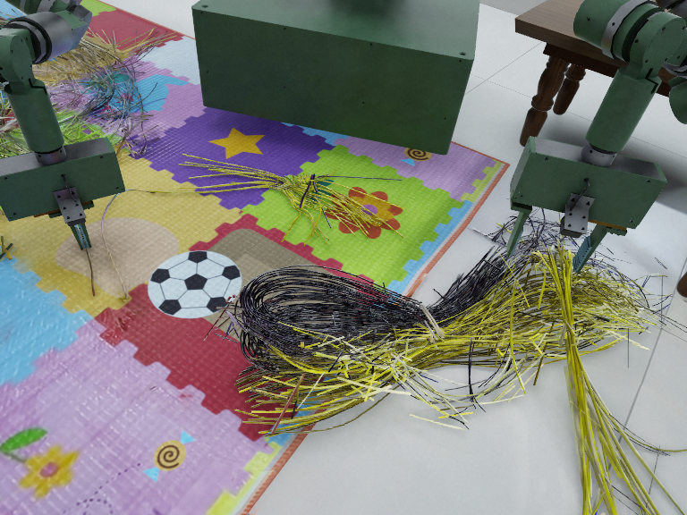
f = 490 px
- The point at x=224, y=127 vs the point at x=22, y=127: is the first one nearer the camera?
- no
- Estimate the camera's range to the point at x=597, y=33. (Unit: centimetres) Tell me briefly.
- It's roughly 51.4 centimetres from the lens.
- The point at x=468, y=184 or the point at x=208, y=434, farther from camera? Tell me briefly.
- The farther one is the point at x=468, y=184.
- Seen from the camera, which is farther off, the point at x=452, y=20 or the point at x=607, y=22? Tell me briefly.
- Looks like the point at x=452, y=20.
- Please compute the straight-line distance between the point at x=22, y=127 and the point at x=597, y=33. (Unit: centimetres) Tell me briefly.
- Straight line: 67.4 centimetres.
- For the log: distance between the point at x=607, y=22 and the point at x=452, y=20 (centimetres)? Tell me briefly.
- My estimate is 50.7 centimetres.
